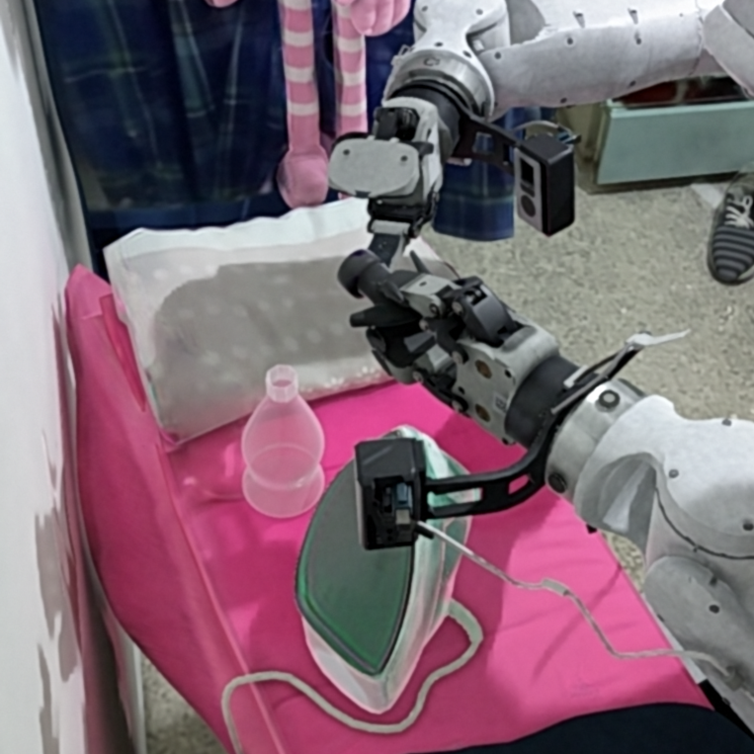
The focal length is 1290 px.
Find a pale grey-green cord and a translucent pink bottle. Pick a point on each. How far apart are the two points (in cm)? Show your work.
Pale grey-green cord: pixel (472, 623), depth ≈ 101.3 cm
Translucent pink bottle: pixel (288, 471), depth ≈ 103.0 cm
Difference across the image ≈ 18.9 cm
Depth difference = 103.0 - 101.3 = 1.7 cm
Distance = √(difference across the image² + depth difference²) = √(18.9² + 1.7²) = 19.0 cm
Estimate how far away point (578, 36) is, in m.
1.01
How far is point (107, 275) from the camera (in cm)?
152.2
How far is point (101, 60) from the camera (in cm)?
133.0
